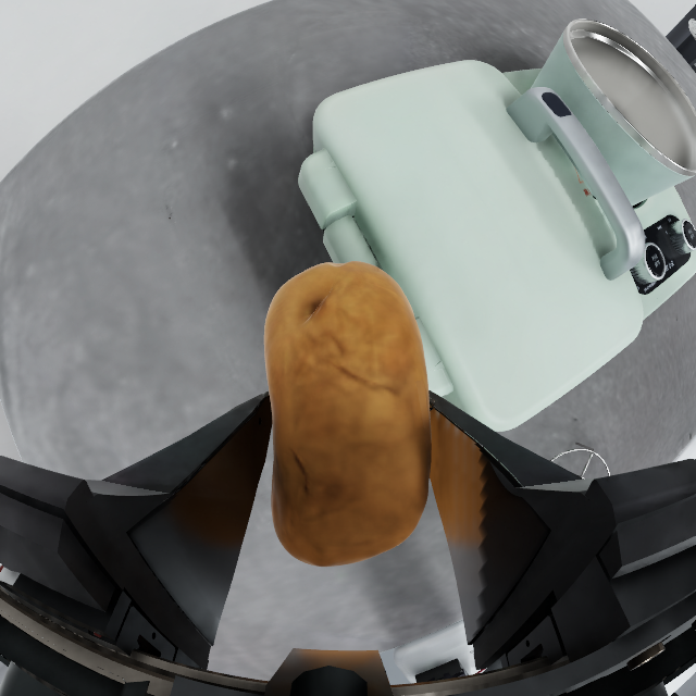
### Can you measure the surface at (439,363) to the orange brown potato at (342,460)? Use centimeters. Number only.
13.0

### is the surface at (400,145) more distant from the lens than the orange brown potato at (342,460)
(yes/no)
Yes.

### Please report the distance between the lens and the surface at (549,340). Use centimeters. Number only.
18.5

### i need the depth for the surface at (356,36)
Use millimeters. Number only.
288

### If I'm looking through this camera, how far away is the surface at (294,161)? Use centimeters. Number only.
28.2

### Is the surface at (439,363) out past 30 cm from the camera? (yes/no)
No.

